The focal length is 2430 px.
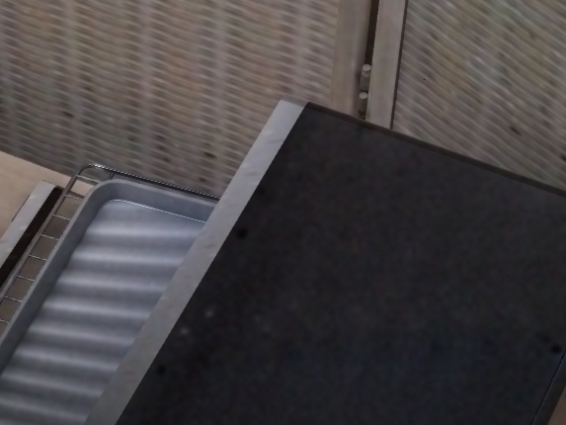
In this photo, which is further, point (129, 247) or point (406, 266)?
point (129, 247)

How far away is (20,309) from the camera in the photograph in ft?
5.274

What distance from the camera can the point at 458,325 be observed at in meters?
1.464

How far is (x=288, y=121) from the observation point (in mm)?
1565

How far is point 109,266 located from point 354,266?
0.717ft

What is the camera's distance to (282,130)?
1.560 m

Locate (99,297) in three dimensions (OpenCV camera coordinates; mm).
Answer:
(-123, 57, 1623)

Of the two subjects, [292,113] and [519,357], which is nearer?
[519,357]

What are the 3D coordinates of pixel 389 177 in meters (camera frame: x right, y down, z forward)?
(0.067, -0.022, 1.534)

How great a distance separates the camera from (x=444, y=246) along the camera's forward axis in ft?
4.924

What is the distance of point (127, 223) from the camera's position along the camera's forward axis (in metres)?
1.662

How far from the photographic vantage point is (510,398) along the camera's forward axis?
143.2 cm

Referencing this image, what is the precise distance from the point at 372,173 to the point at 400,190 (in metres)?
0.022

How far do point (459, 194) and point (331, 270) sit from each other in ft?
0.330

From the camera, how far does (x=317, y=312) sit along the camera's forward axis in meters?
1.471

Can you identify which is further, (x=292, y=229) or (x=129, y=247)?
(x=129, y=247)

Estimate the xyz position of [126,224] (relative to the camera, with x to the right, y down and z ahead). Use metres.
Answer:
(-0.107, 0.008, 1.662)

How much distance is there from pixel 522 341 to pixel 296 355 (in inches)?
5.33

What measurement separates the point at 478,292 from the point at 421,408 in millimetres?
92

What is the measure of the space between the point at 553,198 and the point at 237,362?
0.762 ft

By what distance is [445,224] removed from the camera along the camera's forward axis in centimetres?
151.1
